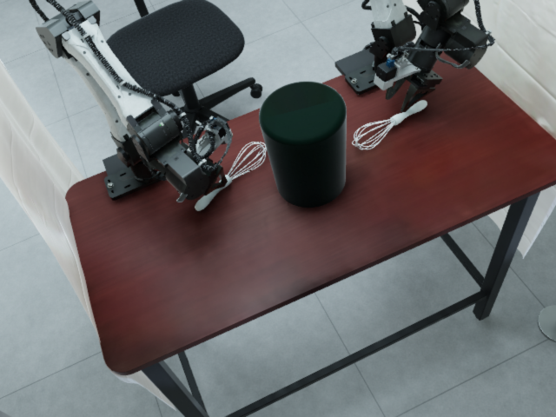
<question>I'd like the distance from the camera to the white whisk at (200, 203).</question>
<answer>3.9 ft or so.</answer>
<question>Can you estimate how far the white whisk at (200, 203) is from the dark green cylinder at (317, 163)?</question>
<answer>Roughly 0.9 ft.</answer>
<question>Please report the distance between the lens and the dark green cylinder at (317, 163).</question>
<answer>Close to 3.4 ft.</answer>
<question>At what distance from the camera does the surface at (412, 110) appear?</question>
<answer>That's 4.1 ft.</answer>
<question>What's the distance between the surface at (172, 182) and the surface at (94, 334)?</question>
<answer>Looks like 3.6 ft.</answer>
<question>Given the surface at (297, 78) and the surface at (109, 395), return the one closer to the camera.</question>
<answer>The surface at (109, 395) is closer to the camera.</answer>
